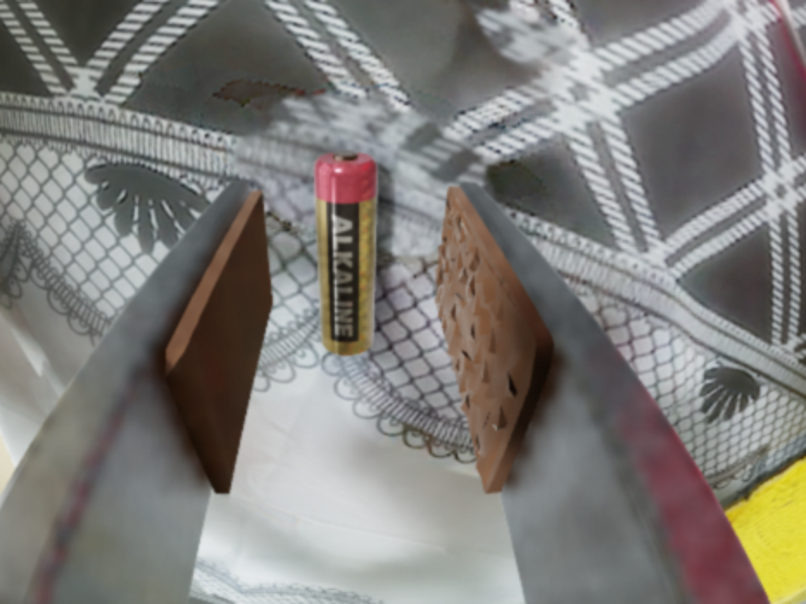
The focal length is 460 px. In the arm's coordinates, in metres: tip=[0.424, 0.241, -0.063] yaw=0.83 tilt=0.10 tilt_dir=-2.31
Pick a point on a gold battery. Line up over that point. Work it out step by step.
Gold battery: pixel (346, 313)
Spot straight below the gripper: (358, 224)
Gap right in the picture ≈ -0.002 m
Gap up in the picture ≈ -0.023 m
Picture right, in the arm's axes = (cos(yaw), sin(yaw)) = (cos(0.83), sin(0.83)) = (0.675, 0.738)
Picture up, in the arm's axes = (-sin(yaw), cos(yaw)) = (-0.738, 0.675)
Move = gap right * picture right + gap up * picture up = -0.002 * (0.675, 0.738) + (-0.023) * (-0.738, 0.675) = (0.016, -0.017) m
Target = tip + move = (0.424, 0.241) + (0.016, -0.017) = (0.440, 0.224) m
Distance to move = sqrt(0.016^2 + (-0.017)^2) = 0.023 m
Lined up before the move (within 0.02 m)? 0.023 >= 0.02, so no
